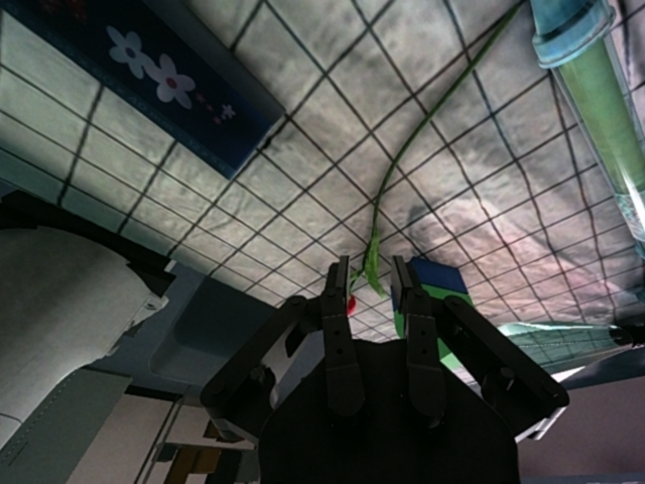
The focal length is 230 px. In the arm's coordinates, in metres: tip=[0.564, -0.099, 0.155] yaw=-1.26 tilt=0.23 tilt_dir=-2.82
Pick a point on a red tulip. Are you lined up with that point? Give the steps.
Red tulip: pixel (371, 278)
Spot straight below the gripper: (367, 208)
Offset right in the image ≈ 0.006 m
Offset up in the image ≈ -0.081 m
Image right, in the arm's axes = (cos(yaw), sin(yaw)) = (cos(-1.26), sin(-1.26)) = (0.306, -0.952)
Image up, in the arm's axes = (-sin(yaw), cos(yaw)) = (0.952, 0.306)
Move = offset right × image right + offset up × image up = 0.006 × (0.306, -0.952) + (-0.081) × (0.952, 0.306) = (-0.075, -0.030) m
Target = tip + move = (0.564, -0.099) + (-0.075, -0.030) = (0.489, -0.129) m
Length of the move = √((-0.075)² + (-0.030)²) = 0.081 m
Lined up (within 0.02 m)? 0.081 ≥ 0.02, so no
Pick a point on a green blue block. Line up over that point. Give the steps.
Green blue block: pixel (424, 269)
Spot straight below the gripper: (367, 208)
Offset right in the image ≈ 0.064 m
Offset up in the image ≈ -0.068 m
Image right, in the arm's axes = (cos(yaw), sin(yaw)) = (cos(-1.26), sin(-1.26)) = (0.306, -0.952)
Image up, in the arm's axes = (-sin(yaw), cos(yaw)) = (0.952, 0.306)
Move = offset right × image right + offset up × image up = 0.064 × (0.306, -0.952) + (-0.068) × (0.952, 0.306) = (-0.045, -0.082) m
Target = tip + move = (0.564, -0.099) + (-0.045, -0.082) = (0.519, -0.181) m
Length of the move = √((-0.045)² + (-0.082)²) = 0.094 m
Lined up before the move (within 0.02 m)? 0.094 ≥ 0.02, so no
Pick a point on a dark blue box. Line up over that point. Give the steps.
Dark blue box: pixel (158, 53)
Spot straight below the gripper: (367, 208)
Offset right in the image ≈ -0.110 m
Offset up in the image ≈ 0.118 m
Image right, in the arm's axes = (cos(yaw), sin(yaw)) = (cos(-1.26), sin(-1.26)) = (0.306, -0.952)
Image up, in the arm's axes = (-sin(yaw), cos(yaw)) = (0.952, 0.306)
Move = offset right × image right + offset up × image up = -0.110 × (0.306, -0.952) + 0.118 × (0.952, 0.306) = (0.079, 0.141) m
Target = tip + move = (0.564, -0.099) + (0.079, 0.141) = (0.643, 0.042) m
Length of the move = √(0.079² + 0.141²) = 0.162 m
Lined up before the move (within 0.02 m)? 0.162 ≥ 0.02, so no
